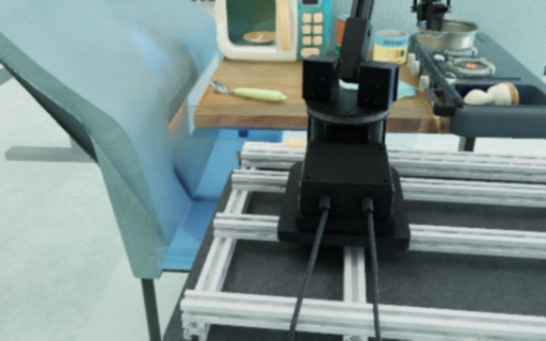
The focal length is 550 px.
is the spoon at 245,92 behind point 516,50 depth-wise
Answer: No
Between the silver container at 456,35 and point 318,215, which is further from where the shot was taken?
Answer: The silver container at 456,35
Range to point 153,271? Round it.
Answer: 92 cm
For this image, determine the depth of point 163,134. Round it.
Answer: 94 cm
Estimate the camera's range to point 465,50. Round it.
Answer: 101 cm
how far is the spoon at 245,92 from the silver container at 456,35 in real life
Round it.
Answer: 35 cm
Check if point 298,72 is closer to camera than point 477,336.
Answer: No
